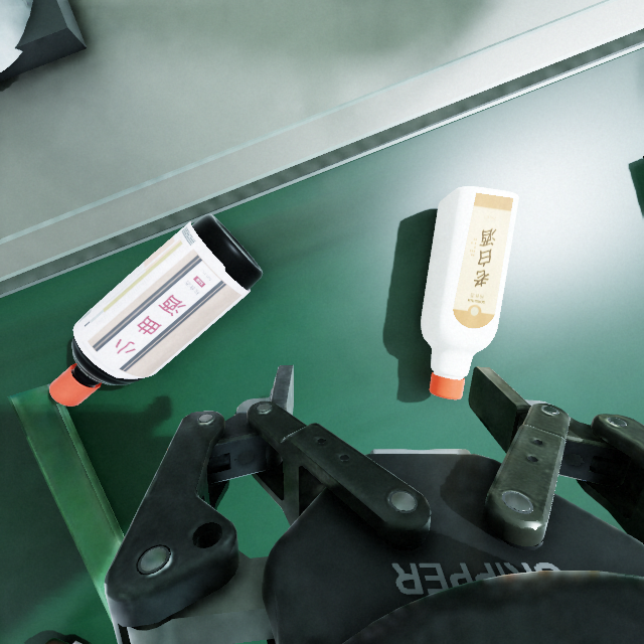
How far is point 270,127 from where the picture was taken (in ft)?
1.01

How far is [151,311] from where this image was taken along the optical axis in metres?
0.25

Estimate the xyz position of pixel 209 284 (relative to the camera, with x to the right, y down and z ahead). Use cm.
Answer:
(-8.7, -2.9, 25.5)

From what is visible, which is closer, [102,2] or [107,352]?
[107,352]

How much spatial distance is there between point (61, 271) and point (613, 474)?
1.396 feet

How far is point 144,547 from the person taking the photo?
0.212 feet

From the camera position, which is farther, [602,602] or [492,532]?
[492,532]

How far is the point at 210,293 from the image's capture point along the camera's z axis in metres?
0.26

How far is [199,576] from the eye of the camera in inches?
2.44

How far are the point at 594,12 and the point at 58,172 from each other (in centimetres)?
50.6

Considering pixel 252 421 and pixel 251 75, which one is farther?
pixel 251 75

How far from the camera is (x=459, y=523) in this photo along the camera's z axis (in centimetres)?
7.3

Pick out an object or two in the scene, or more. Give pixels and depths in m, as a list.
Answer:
- black bottle [133, 345]: 0.256 m
- white bottle [457, 273]: 0.270 m
- green belt cleat [57, 458]: 0.310 m

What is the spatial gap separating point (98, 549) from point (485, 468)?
0.39m

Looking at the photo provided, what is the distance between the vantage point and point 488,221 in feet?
0.88

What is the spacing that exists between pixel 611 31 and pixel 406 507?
1.445 ft

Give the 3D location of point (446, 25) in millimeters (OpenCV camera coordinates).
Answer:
(116, -275, 304)

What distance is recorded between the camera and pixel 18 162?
306 millimetres
